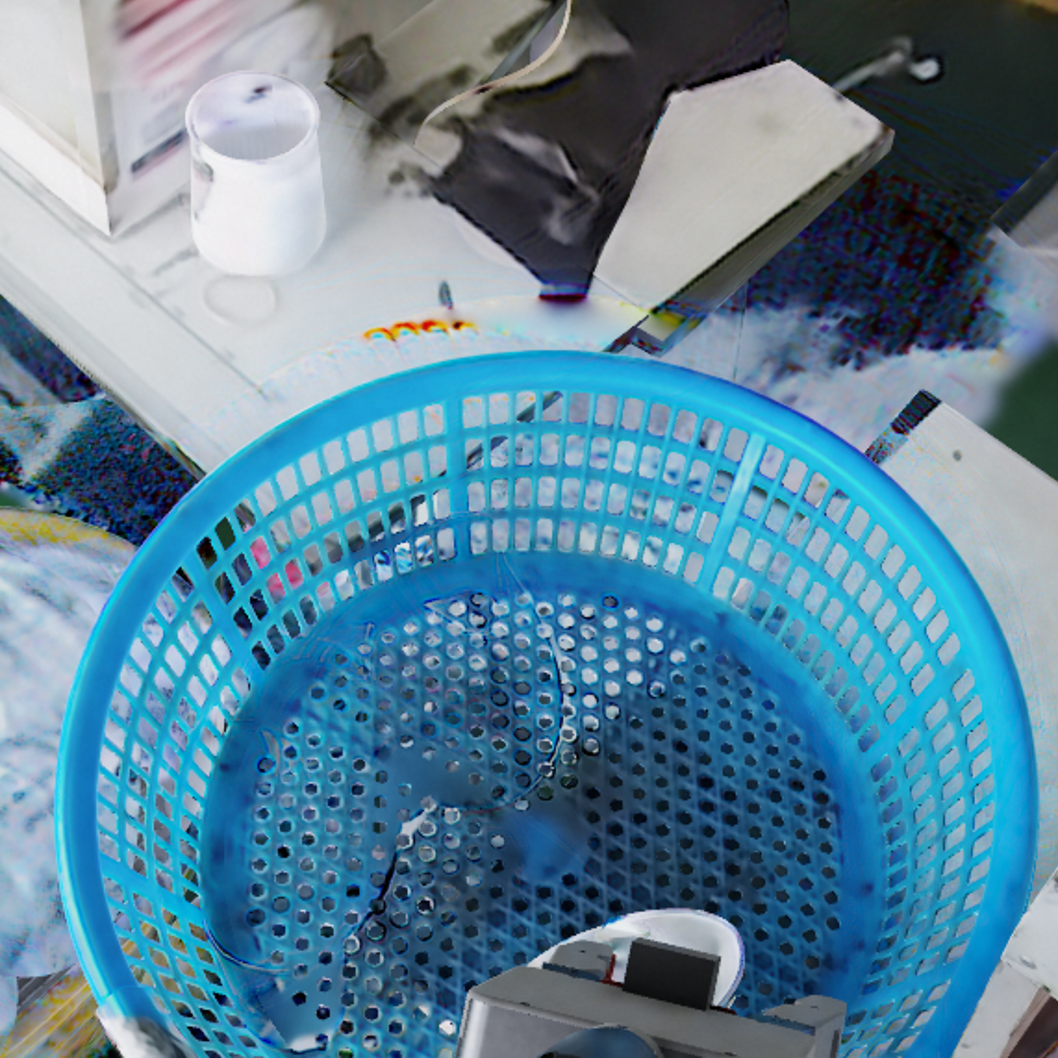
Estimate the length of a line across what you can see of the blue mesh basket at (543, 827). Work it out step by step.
True size ≈ 53.2 cm
Edge pixels: (66, 704), (1026, 704)
Size in pixels = 1026 − 66 = 960 px
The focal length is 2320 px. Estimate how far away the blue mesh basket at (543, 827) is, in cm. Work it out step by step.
Distance from the camera = focal length × true size ÷ size in pixels = 2320 × 53.2 ÷ 960 = 128.6 cm
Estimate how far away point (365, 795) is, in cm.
137.8
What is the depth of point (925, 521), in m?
1.377
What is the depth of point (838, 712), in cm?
143.0
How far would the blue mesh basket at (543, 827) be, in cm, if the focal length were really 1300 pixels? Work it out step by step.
Distance from the camera = focal length × true size ÷ size in pixels = 1300 × 53.2 ÷ 960 = 72.0 cm
